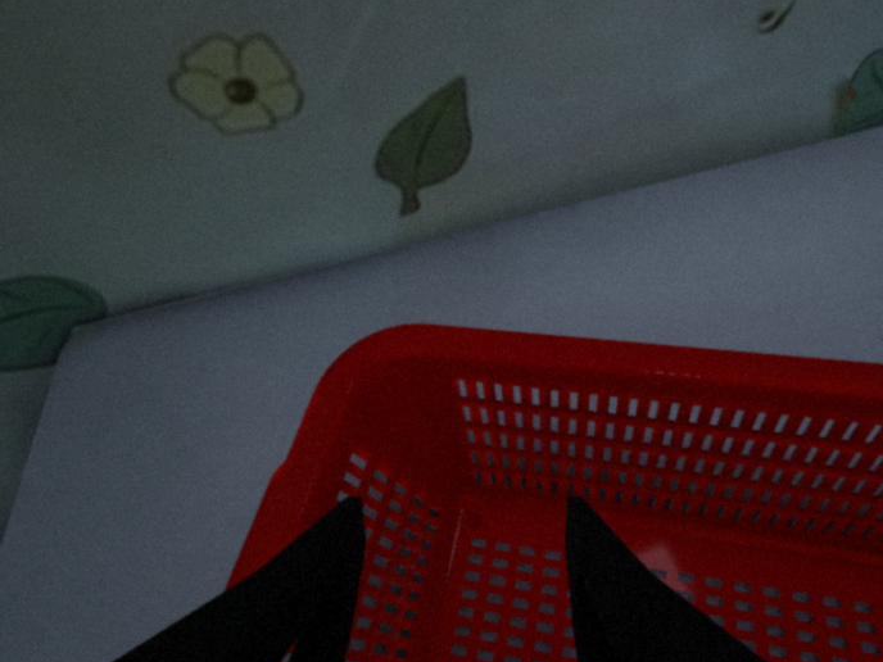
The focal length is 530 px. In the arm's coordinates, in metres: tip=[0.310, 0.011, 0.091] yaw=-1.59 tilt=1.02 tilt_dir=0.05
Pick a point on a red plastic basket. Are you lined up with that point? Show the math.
Red plastic basket: at (377, 388)
Where the gripper would land if lowered vertically: (515, 611)
Error right in the picture ≈ -0.045 m
Error up in the picture ≈ 0.066 m
Picture right, in the arm's axes = (cos(yaw), sin(yaw)) = (cos(-1.59), sin(-1.59)) = (-0.019, -1.000)
Picture up, in the arm's axes = (-sin(yaw), cos(yaw)) = (1.000, -0.019)
Move = error right × picture right + error up × picture up = -0.045 × (-0.019, -1.000) + 0.066 × (1.000, -0.019) = (0.067, 0.044) m
Target = tip + move = (0.310, 0.011) + (0.067, 0.044) = (0.377, 0.055) m
Length of the move = √(0.067² + 0.044²) = 0.080 m
Lined up (within 0.02 m)? 0.080 ≥ 0.02, so no
